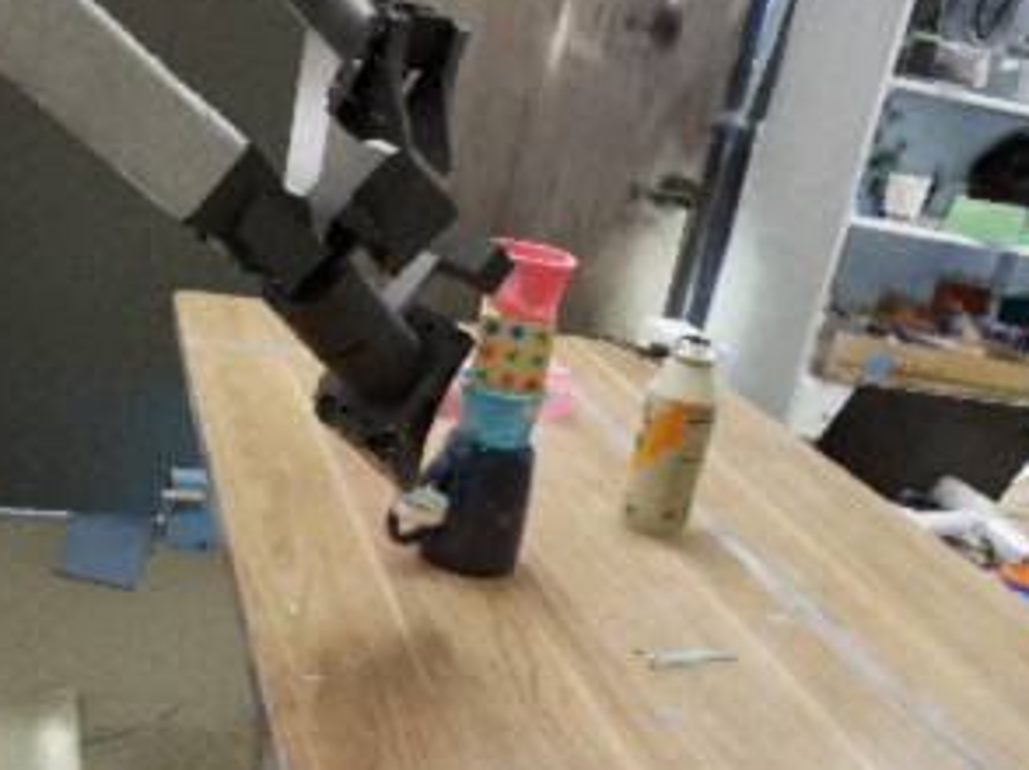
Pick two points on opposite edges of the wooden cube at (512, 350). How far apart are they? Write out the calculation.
Actual span ≈ 5.7 cm
Endpoints: (504, 391), (519, 318)
Span in the image = √((519 - 504)² + (391 - 318)²) = 75 px
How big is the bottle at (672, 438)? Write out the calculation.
Actual span ≈ 18.7 cm
Endpoints: (648, 538), (698, 336)
Span in the image = √((698 - 648)² + (538 - 336)²) = 208 px
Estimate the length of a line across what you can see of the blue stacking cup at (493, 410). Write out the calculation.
Actual span ≈ 5.9 cm
Endpoints: (458, 403), (534, 420)
Span in the image = √((534 - 458)² + (420 - 403)²) = 78 px
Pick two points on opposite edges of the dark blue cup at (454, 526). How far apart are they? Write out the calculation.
Actual span ≈ 10.8 cm
Endpoints: (445, 573), (472, 441)
Span in the image = √((472 - 445)² + (573 - 441)²) = 135 px
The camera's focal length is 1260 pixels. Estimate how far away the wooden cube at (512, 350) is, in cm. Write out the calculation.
Distance from the camera = focal length · actual span / span in the image = 1260 · 5.7 / 75 = 95.8 cm
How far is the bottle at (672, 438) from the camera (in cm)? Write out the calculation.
Distance from the camera = focal length · actual span / span in the image = 1260 · 18.7 / 208 = 113.3 cm
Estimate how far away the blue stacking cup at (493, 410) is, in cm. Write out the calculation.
Distance from the camera = focal length · actual span / span in the image = 1260 · 5.9 / 78 = 95.3 cm
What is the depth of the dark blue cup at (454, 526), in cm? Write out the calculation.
Distance from the camera = focal length · actual span / span in the image = 1260 · 10.8 / 135 = 100.8 cm
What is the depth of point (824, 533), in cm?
124.0
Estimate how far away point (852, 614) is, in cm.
106.7
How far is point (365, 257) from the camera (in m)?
0.762
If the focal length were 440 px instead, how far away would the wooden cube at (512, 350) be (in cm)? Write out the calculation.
Distance from the camera = focal length · actual span / span in the image = 440 · 5.7 / 75 = 33.4 cm
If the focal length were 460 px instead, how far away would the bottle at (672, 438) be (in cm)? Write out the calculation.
Distance from the camera = focal length · actual span / span in the image = 460 · 18.7 / 208 = 41.4 cm
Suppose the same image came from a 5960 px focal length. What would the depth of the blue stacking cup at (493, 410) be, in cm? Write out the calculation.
Distance from the camera = focal length · actual span / span in the image = 5960 · 5.9 / 78 = 450.8 cm
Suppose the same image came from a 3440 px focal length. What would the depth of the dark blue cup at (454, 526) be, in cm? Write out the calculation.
Distance from the camera = focal length · actual span / span in the image = 3440 · 10.8 / 135 = 275.2 cm
